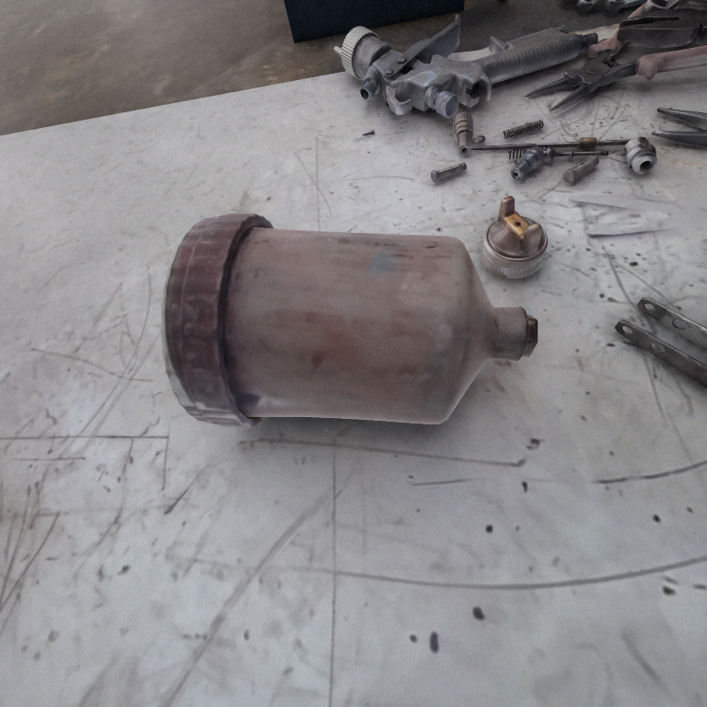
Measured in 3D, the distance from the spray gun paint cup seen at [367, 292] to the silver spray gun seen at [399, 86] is 26 cm.
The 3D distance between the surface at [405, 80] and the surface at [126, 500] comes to 35 cm.
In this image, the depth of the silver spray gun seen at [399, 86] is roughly 32 cm.
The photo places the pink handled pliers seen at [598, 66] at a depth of 30 cm.
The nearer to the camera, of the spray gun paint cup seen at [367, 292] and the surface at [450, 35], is the spray gun paint cup seen at [367, 292].
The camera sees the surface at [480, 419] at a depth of 20 cm.
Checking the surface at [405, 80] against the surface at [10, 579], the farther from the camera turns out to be the surface at [405, 80].
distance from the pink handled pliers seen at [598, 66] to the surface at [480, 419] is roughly 30 cm
